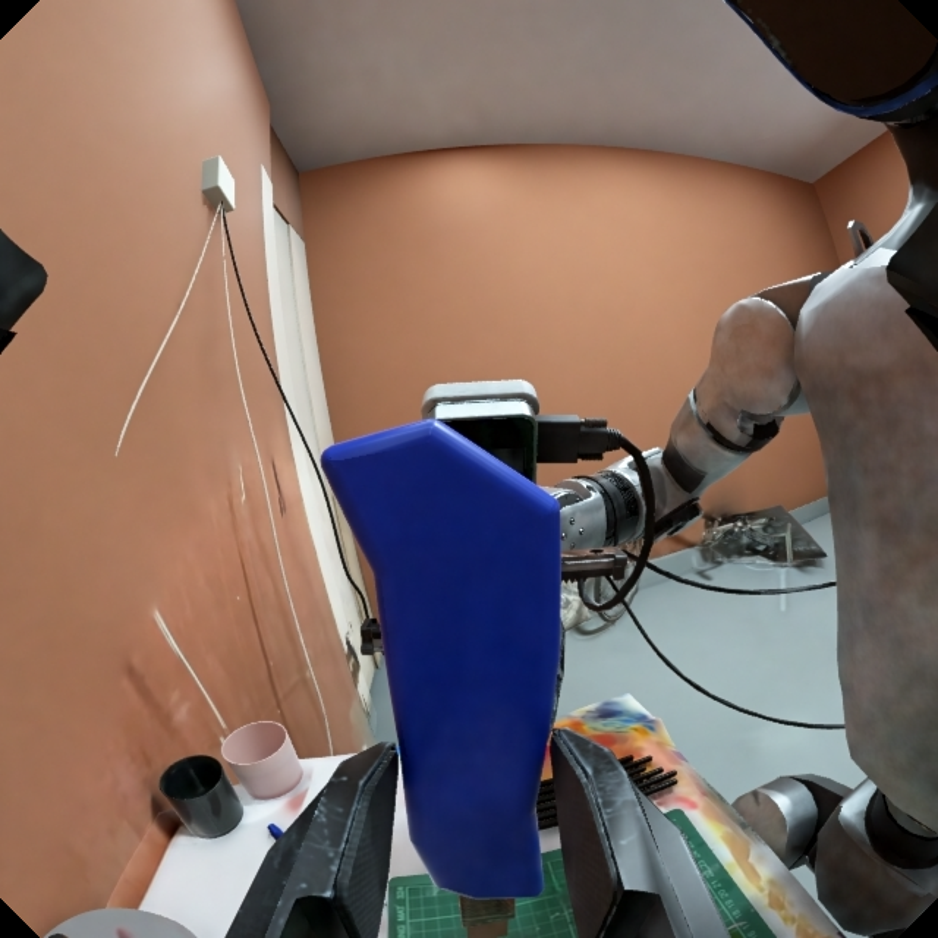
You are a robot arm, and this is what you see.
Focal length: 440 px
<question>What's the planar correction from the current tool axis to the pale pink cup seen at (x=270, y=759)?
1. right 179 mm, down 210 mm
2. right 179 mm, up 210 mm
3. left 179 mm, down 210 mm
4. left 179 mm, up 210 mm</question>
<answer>3. left 179 mm, down 210 mm</answer>
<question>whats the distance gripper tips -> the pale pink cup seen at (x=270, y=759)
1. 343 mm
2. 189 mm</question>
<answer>1. 343 mm</answer>
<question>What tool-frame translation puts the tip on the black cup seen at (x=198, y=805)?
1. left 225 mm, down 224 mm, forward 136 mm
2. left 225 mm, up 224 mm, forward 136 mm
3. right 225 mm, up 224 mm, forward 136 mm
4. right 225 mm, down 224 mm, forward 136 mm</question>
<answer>1. left 225 mm, down 224 mm, forward 136 mm</answer>
